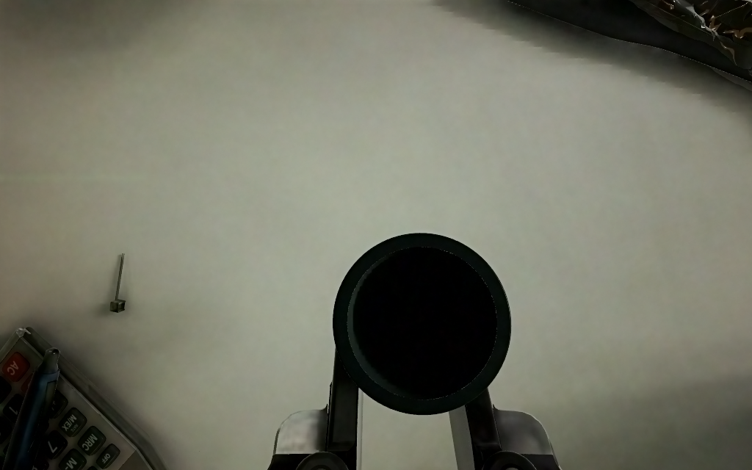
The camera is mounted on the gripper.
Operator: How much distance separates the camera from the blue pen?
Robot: 21.2 centimeters
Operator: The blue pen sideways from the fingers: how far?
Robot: 18.2 centimeters left
